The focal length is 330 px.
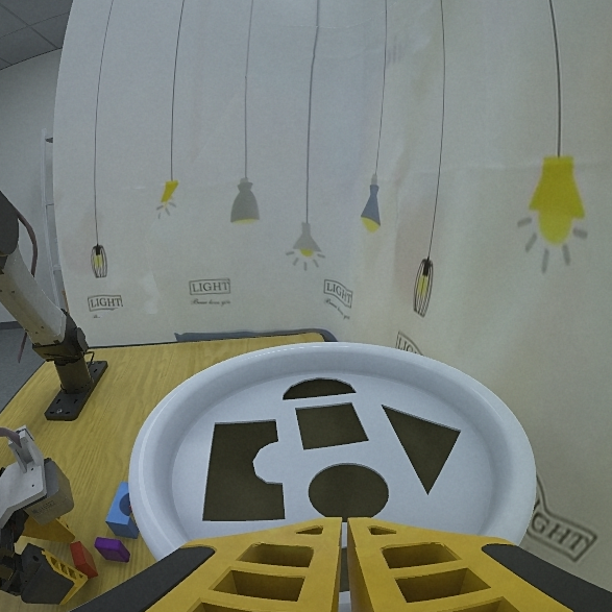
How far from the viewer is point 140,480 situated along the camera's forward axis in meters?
0.104

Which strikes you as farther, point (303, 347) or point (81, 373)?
point (81, 373)

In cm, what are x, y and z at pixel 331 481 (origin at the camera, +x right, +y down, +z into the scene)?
(1.9, 15.2, 26.1)

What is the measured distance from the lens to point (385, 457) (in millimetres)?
139

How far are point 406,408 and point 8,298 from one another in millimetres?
477

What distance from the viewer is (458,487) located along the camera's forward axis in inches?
4.56

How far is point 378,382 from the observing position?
20.2 cm

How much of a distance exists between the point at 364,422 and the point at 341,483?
0.134m

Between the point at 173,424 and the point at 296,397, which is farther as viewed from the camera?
the point at 296,397

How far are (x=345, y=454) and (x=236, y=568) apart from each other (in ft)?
0.375

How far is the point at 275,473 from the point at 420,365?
10.7cm

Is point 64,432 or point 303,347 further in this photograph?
point 64,432

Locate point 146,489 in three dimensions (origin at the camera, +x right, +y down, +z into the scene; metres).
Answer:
(-0.060, 0.067, 0.101)

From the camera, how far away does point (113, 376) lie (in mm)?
579

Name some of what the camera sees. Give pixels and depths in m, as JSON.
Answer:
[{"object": "white bucket lid", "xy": [168, 493], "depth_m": 0.116}, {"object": "small purple block", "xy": [115, 552], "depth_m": 0.223}]

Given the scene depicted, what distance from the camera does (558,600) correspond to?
0.018 metres

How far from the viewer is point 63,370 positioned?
0.478 meters

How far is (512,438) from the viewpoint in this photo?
11.8 cm
